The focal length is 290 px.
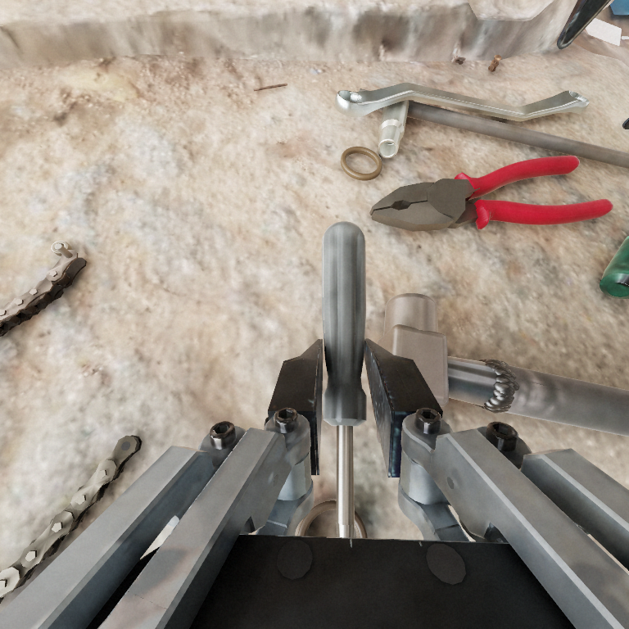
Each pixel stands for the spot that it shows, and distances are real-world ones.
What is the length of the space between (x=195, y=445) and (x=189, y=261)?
0.348 feet

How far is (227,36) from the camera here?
0.24 meters

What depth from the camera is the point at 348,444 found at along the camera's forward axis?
4.09 inches

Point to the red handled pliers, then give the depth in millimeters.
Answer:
(400, 206), 213 millimeters

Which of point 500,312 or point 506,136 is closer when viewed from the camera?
point 500,312

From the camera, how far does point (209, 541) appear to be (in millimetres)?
35

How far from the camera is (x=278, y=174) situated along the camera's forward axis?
0.22m

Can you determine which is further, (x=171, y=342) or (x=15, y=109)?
(x=15, y=109)

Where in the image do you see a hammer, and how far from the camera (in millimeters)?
[528,395], 147 millimeters

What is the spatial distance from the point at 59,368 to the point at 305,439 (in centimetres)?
15.5

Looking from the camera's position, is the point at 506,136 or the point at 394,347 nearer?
the point at 394,347

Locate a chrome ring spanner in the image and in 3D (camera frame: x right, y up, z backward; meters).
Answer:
[546, 106], at (0.220, 0.197, -0.275)

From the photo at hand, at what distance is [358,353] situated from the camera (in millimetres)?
115

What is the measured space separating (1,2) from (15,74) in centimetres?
4.2

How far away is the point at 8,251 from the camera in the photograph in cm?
16.5

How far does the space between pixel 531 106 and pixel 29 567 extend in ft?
1.52

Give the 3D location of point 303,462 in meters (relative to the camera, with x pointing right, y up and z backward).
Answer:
(-0.002, -0.032, -0.063)

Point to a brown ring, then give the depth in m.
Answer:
(377, 163), 0.230 m

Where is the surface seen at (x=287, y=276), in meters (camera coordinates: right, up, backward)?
(-0.017, 0.025, -0.187)

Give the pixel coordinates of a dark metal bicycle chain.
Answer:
(110, 468)

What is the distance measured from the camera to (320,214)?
21.0 cm

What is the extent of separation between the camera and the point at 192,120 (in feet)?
0.73
